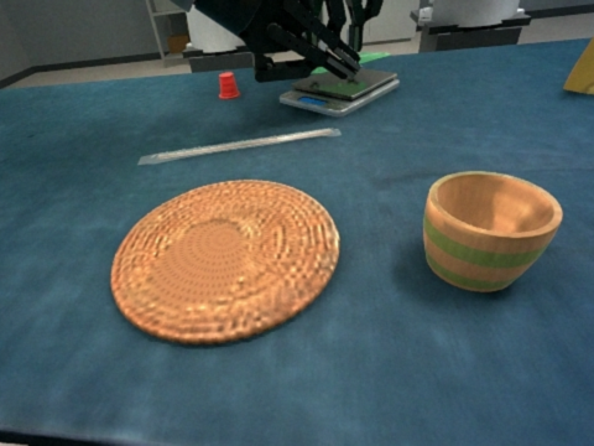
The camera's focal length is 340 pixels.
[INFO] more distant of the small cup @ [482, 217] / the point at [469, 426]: the small cup @ [482, 217]
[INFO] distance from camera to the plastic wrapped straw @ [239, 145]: 35 cm
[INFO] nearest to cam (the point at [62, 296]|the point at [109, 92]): the point at [62, 296]
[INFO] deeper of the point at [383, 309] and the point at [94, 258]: the point at [94, 258]
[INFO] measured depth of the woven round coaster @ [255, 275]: 21 cm
